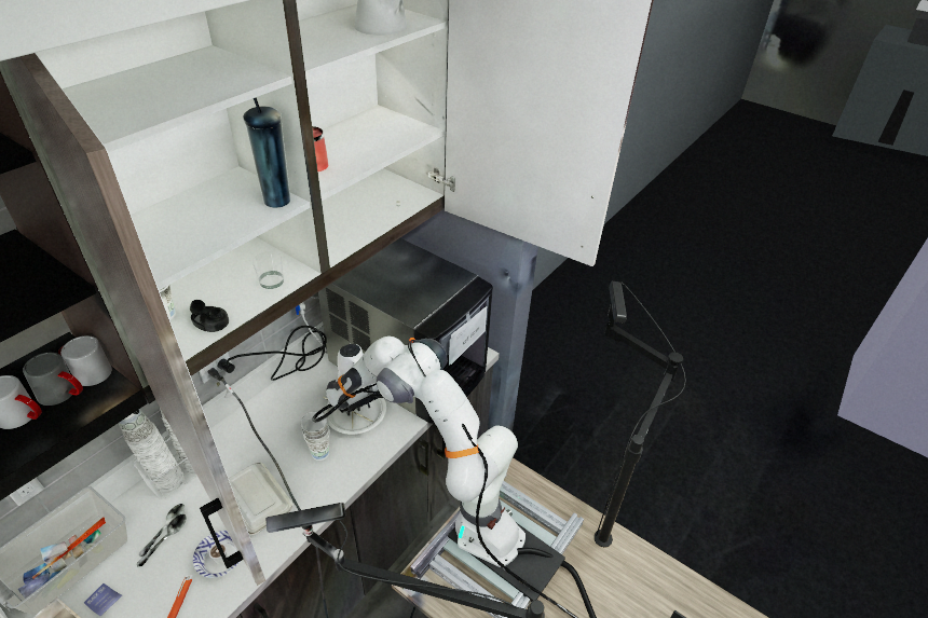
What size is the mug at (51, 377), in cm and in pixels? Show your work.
Real span ≈ 12.5 cm
Endpoints: (39, 353), (64, 401)
Span in pixels = √((64 - 39)² + (401 - 353)²) = 54 px
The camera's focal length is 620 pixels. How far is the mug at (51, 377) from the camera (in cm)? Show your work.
Distance from the camera = focal length × real span / span in pixels = 620 × 12.5 / 54 = 143.5 cm
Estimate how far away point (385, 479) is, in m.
2.28
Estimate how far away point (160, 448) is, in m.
1.93
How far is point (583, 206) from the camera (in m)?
1.99
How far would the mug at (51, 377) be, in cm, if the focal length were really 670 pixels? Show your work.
Distance from the camera = focal length × real span / span in pixels = 670 × 12.5 / 54 = 155.1 cm
